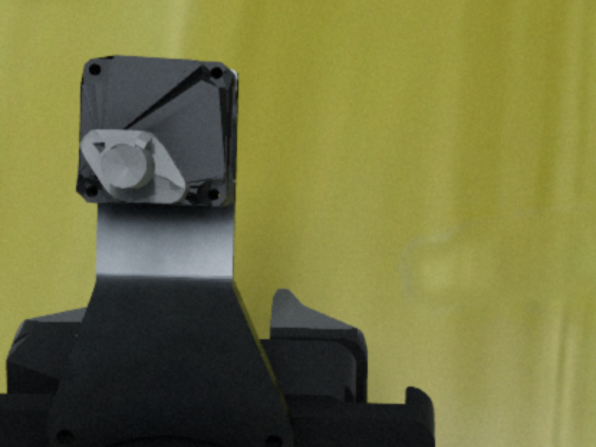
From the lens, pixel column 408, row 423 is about 33.9 centimetres away.
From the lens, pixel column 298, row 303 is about 41.0 centimetres away.
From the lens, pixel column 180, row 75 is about 30.4 centimetres away.
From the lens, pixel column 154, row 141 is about 30.2 centimetres away.
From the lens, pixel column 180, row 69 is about 30.4 centimetres away.
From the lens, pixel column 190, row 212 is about 32.5 centimetres away.
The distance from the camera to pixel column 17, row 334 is 37.0 centimetres.
